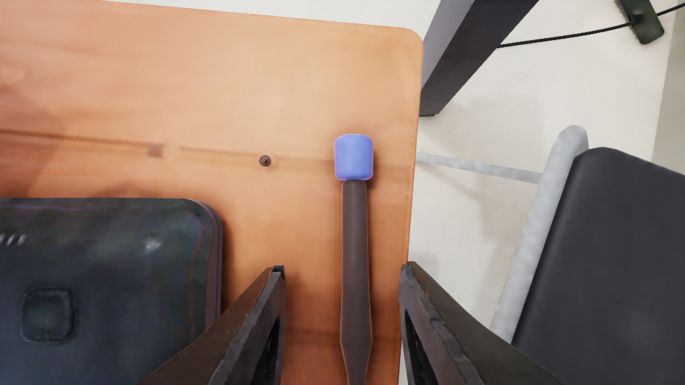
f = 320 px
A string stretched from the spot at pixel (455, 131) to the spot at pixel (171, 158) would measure twenty-one inches.
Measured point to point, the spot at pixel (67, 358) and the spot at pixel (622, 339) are eleven inches apart.
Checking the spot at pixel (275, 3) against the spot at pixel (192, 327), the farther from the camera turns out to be the spot at pixel (275, 3).
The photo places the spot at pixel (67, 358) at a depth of three inches.
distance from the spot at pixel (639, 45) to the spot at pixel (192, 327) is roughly thirty-two inches
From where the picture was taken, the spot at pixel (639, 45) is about twenty-three inches away.
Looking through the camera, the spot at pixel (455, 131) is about twenty-two inches away.
